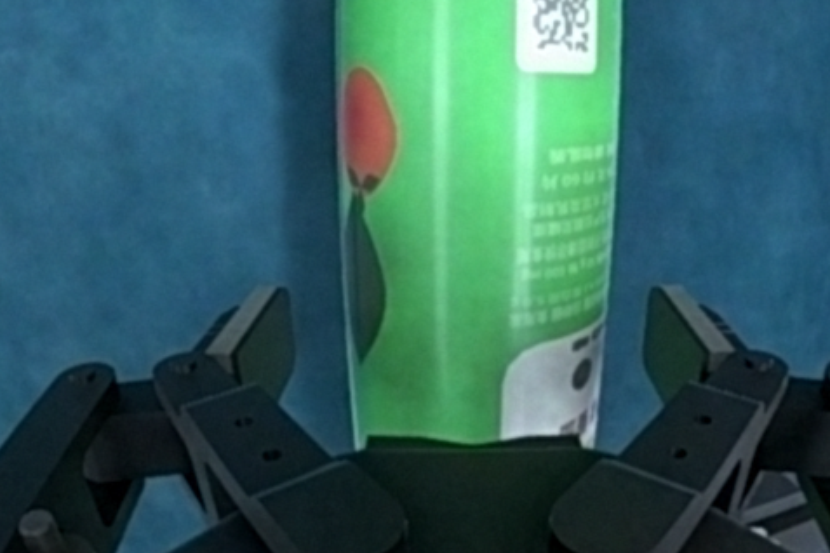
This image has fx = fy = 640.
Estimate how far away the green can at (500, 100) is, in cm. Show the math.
Real size ≈ 5.9 cm
Opposite edges: (337, 100), (617, 100)
Apparent size = 617 - 337 = 280 px
Depth = focal length * real size / apparent size = 640 * 5.9 / 280 = 13.5 cm
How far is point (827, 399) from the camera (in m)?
0.097
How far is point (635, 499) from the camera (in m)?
0.061
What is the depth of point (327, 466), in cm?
6.9
